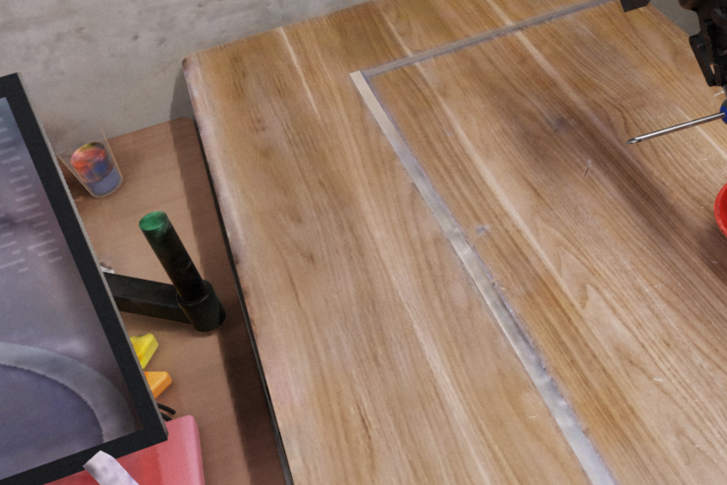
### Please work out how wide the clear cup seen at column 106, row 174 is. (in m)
0.07 m

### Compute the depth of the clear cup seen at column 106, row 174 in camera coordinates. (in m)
1.39 m

